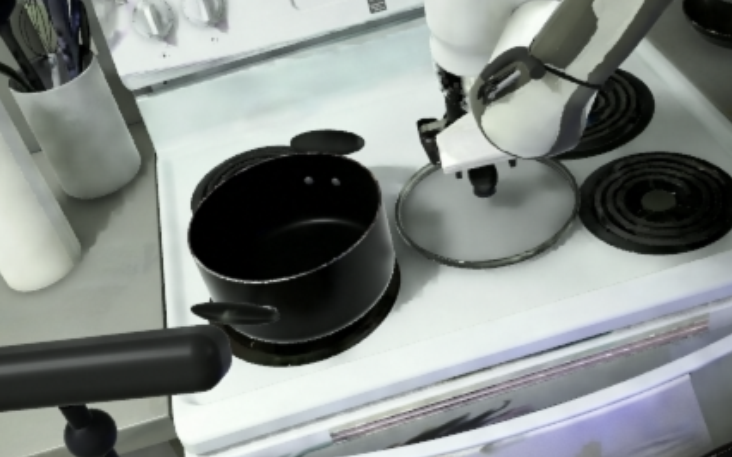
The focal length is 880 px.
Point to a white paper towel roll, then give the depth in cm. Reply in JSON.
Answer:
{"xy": [0, 219], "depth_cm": 107.6}

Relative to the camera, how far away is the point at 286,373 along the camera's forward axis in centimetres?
96.3

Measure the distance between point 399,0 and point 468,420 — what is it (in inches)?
24.02

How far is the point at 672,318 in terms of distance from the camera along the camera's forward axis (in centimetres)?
95.7

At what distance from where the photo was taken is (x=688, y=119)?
116.4cm

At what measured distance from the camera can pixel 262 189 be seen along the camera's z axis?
108.8 centimetres

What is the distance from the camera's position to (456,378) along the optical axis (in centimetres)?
95.4

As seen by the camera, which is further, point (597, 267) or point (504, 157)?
point (597, 267)

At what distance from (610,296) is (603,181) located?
19.1 centimetres

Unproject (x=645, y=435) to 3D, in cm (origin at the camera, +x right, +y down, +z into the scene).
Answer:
(31.3, 23.2, 97.9)

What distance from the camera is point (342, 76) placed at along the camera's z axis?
134.0cm

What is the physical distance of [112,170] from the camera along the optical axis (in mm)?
1270

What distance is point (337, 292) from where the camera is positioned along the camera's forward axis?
3.050 ft

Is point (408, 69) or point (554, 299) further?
point (408, 69)

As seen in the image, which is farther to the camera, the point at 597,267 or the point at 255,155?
the point at 255,155

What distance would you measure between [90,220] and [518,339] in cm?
64.9

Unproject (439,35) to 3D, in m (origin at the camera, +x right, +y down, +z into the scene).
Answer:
(0.067, -0.176, 0.807)

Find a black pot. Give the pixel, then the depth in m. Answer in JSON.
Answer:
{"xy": [294, 267], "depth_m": 1.069}

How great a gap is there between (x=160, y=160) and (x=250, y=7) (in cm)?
26.7
